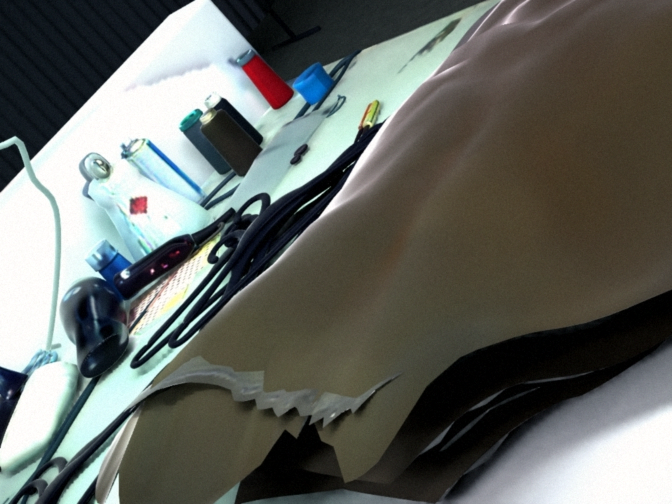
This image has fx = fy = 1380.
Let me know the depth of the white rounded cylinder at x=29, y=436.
1.63 m from the camera.
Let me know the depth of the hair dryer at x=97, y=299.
1.76 m from the camera.
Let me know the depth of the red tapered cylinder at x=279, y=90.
2.08 m from the camera.
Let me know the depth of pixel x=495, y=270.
0.93 m from the camera.
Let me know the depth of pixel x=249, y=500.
1.10 m from the camera.
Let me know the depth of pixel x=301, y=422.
0.93 m from the camera.
